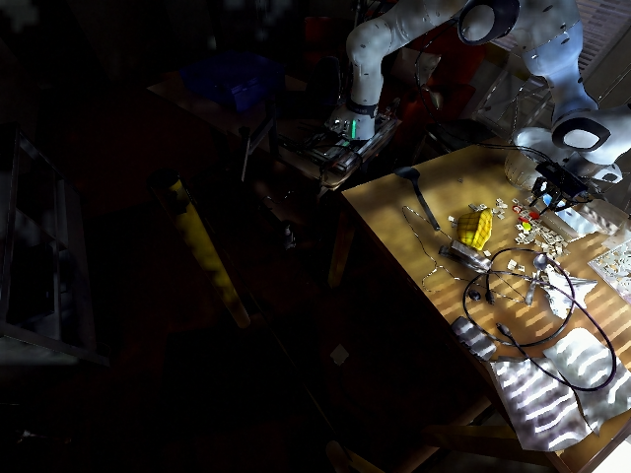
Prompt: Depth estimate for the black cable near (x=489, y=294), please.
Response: 725 millimeters

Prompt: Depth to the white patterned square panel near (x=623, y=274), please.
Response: 740 millimeters

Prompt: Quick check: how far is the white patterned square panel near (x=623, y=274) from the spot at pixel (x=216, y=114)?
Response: 1611 millimeters

